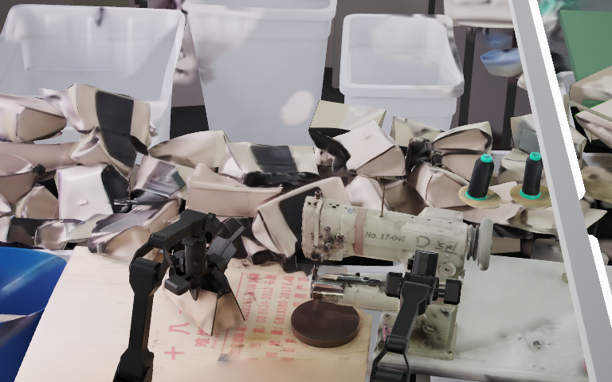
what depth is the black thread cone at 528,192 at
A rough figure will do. about 3.5 m
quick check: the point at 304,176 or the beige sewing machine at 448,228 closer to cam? the beige sewing machine at 448,228
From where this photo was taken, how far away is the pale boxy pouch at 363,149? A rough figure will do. about 3.9 m
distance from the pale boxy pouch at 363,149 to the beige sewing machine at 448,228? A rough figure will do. about 0.8 m
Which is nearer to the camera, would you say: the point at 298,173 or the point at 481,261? the point at 481,261
